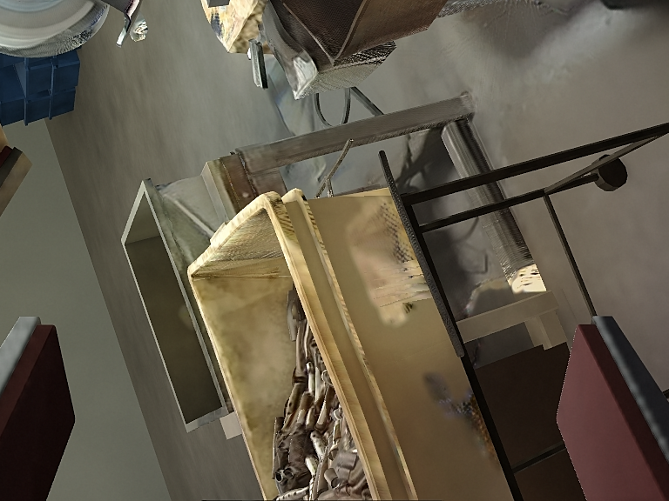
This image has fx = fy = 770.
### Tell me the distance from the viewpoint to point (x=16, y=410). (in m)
0.116

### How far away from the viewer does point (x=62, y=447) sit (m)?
0.138

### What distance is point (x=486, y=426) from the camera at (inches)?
32.4

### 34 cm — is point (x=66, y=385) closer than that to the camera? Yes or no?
yes

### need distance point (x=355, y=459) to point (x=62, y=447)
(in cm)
68.6

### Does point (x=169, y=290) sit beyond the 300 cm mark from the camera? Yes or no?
no

